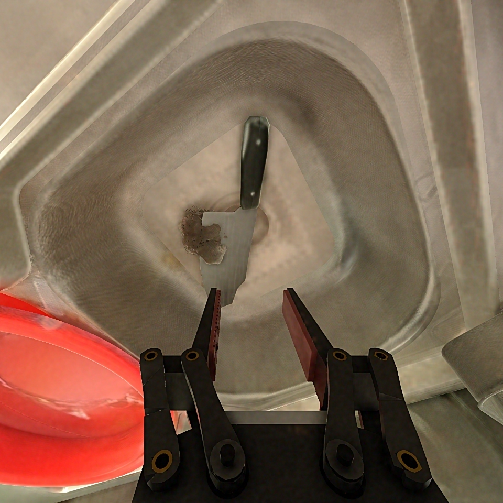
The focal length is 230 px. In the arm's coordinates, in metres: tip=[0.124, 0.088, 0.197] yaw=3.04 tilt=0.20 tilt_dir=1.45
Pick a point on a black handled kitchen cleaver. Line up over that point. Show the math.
Black handled kitchen cleaver: pixel (230, 221)
Where the gripper would land: (243, 219)
Gap right in the picture ≈ -0.020 m
Gap up in the picture ≈ 0.000 m
Picture right, in the arm's axes = (cos(yaw), sin(yaw)) = (cos(3.04), sin(3.04)) = (-0.995, 0.101)
Picture up, in the arm's axes = (-sin(yaw), cos(yaw)) = (-0.101, -0.995)
Move = gap right × picture right + gap up × picture up = -0.020 × (-0.995, 0.101) + 0.000 × (-0.101, -0.995) = (0.020, -0.002) m
New position = tip + move = (0.124, 0.088) + (0.020, -0.002) = (0.144, 0.086) m
Distance to move = √(0.020² + (-0.002)²) = 0.02010 m
Already lined up (within 0.02 m)? 0.02010 ≥ 0.02, so no
